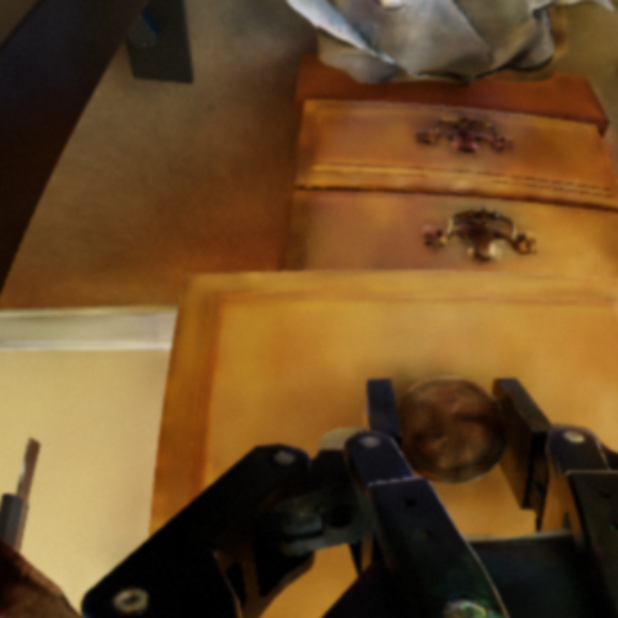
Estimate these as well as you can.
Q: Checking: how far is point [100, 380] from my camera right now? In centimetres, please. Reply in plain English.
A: Roughly 117.9cm from the viewpoint.
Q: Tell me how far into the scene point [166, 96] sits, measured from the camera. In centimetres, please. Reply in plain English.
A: That's 84.9cm.
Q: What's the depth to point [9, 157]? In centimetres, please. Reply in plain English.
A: It's roughly 31.0cm from the lens.
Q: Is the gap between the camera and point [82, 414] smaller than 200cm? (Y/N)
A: Y
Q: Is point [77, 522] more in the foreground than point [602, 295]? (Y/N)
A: N
